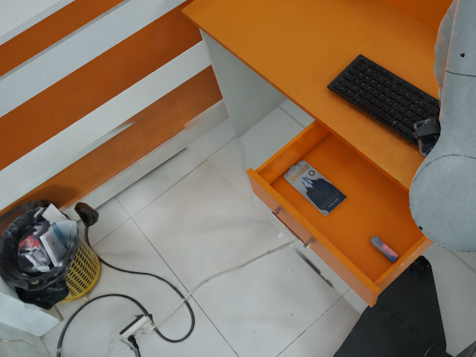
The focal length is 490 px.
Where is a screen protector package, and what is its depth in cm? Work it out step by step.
Location: (326, 197)
Opposite edges: (291, 166), (336, 206)
Apparent span = √((336 − 291)² + (206 − 166)²) = 60 px
Physical span ≈ 16.3 cm
Depth = focal length × physical span / apparent span = 490 × 16.3 / 60 = 133.1 cm
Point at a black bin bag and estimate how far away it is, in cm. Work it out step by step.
Location: (36, 250)
Opposite edges: (26, 271), (61, 220)
Apparent span = √((61 − 26)² + (271 − 220)²) = 62 px
Physical span ≈ 20.6 cm
Depth = focal length × physical span / apparent span = 490 × 20.6 / 62 = 162.8 cm
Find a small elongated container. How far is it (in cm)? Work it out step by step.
Location: (391, 256)
Opposite edges: (372, 238), (395, 259)
Apparent span = √((395 − 372)² + (259 − 238)²) = 31 px
Physical span ≈ 6.9 cm
Depth = focal length × physical span / apparent span = 490 × 6.9 / 31 = 109.1 cm
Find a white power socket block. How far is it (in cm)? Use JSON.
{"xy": [136, 329], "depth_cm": 173.6}
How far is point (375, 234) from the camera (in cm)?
115.6
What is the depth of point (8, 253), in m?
1.708
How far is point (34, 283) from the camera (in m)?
1.601
